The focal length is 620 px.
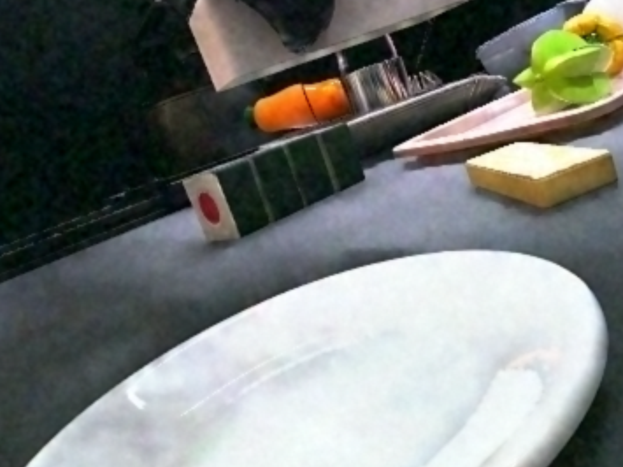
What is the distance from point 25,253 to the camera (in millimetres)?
568

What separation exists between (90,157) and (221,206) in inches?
20.98

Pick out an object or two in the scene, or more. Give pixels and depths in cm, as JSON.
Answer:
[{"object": "green star fruit", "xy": [553, 92], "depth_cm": 31.6}, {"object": "pink tray", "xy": [499, 129], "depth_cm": 30.1}, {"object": "orange toy vegetable", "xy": [295, 113], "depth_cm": 54.3}, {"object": "yellow block", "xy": [539, 174], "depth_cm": 18.1}]

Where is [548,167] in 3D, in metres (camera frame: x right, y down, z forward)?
(0.074, -0.020, 0.186)

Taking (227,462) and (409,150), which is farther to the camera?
(409,150)

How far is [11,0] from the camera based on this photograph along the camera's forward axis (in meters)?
0.774

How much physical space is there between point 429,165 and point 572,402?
0.918 ft

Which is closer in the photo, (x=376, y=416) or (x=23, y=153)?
(x=376, y=416)

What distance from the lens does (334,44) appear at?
6.06 inches

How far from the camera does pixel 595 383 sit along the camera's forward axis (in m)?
0.076

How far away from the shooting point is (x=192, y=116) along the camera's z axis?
0.639 metres

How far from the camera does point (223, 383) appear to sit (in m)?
0.138

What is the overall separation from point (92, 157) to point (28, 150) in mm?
74

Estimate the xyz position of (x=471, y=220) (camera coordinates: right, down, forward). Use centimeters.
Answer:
(5.3, -0.4, 20.3)

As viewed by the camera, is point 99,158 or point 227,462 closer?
point 227,462

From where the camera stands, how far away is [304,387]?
123 millimetres

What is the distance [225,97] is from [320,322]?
0.529 metres

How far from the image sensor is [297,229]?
11.94 inches
